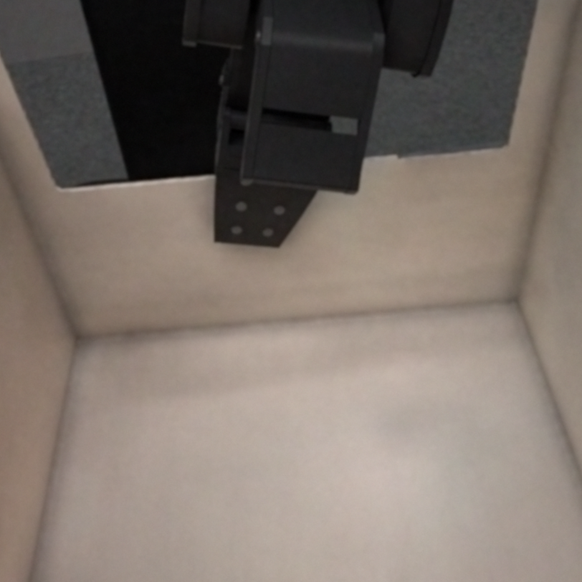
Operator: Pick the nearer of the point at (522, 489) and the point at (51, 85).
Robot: The point at (522, 489)
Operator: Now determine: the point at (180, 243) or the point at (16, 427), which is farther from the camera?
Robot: The point at (180, 243)
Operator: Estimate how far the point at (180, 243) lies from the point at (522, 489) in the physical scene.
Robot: 16.3 cm
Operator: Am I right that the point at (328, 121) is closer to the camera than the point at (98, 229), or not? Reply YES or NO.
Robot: YES
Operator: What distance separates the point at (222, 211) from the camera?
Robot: 27.9 cm
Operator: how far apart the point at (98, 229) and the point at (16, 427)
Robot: 8.3 cm
